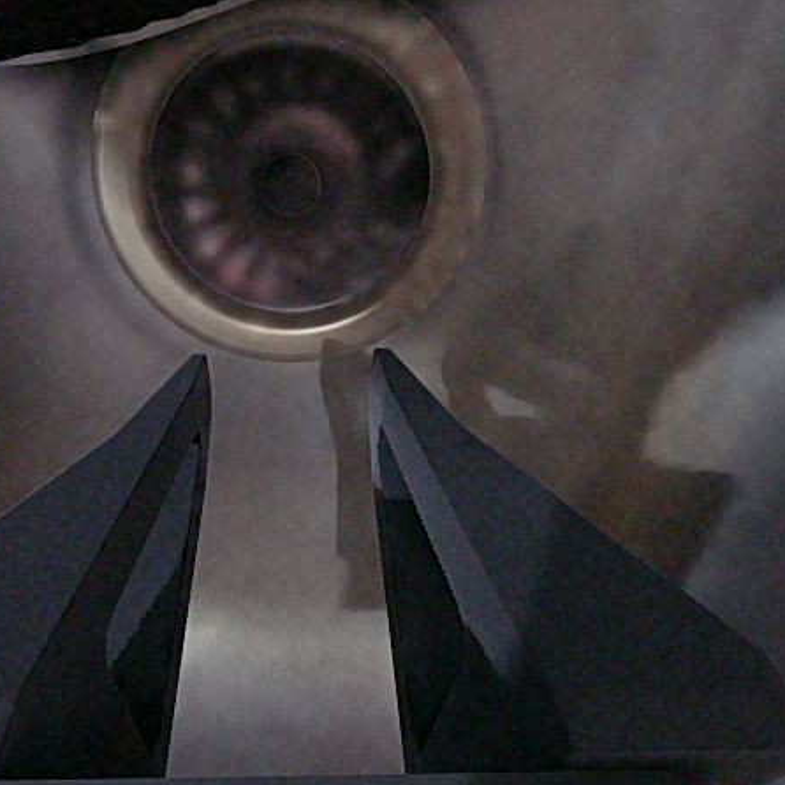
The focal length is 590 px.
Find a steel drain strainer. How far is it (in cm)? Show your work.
Pixel: (252, 155)
Opposite edges: (289, 29), (289, 314)
Size in the image = 314 - 29 = 285 px
Actual size ≈ 7.5 cm
Depth = focal length · actual size / size in the image = 590 · 7.5 / 285 = 15.5 cm
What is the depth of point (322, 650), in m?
0.21
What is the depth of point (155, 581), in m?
0.10
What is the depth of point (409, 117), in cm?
15.4
